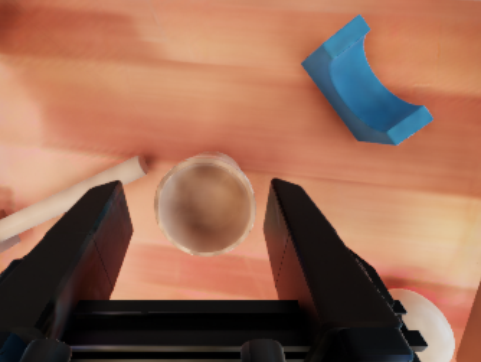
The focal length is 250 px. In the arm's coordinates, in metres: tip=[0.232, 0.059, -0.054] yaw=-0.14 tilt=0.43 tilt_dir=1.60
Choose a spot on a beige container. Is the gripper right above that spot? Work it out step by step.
Beige container: pixel (208, 191)
Where the gripper would land: (204, 186)
Error right in the image ≈ 0.001 m
Error up in the image ≈ -0.003 m
Image right, in the arm's axes = (cos(yaw), sin(yaw)) = (cos(-0.14), sin(-0.14)) = (0.990, -0.140)
Image up, in the arm's axes = (-sin(yaw), cos(yaw)) = (0.140, 0.990)
Move = error right × image right + error up × image up = 0.001 × (0.990, -0.140) + (-0.003) × (0.140, 0.990) = (0.001, -0.003) m
Target = tip + move = (0.232, 0.059) + (0.001, -0.003) = (0.233, 0.056) m
Distance to move = √(0.001² + (-0.003)²) = 0.003 m
Lined up (within 0.02 m)? 0.003 < 0.02, so yes
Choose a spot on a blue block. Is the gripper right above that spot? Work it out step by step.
Blue block: pixel (340, 71)
Where the gripper would land: (204, 186)
Error right in the image ≈ 0.068 m
Error up in the image ≈ 0.058 m
Image right, in the arm's axes = (cos(yaw), sin(yaw)) = (cos(-0.14), sin(-0.14)) = (0.990, -0.140)
Image up, in the arm's axes = (-sin(yaw), cos(yaw)) = (0.140, 0.990)
Move = error right × image right + error up × image up = 0.068 × (0.990, -0.140) + 0.058 × (0.140, 0.990) = (0.075, 0.048) m
Target = tip + move = (0.232, 0.059) + (0.075, 0.048) = (0.307, 0.107) m
Distance to move = √(0.075² + 0.048²) = 0.089 m
Lined up (within 0.02 m)? 0.089 ≥ 0.02, so no
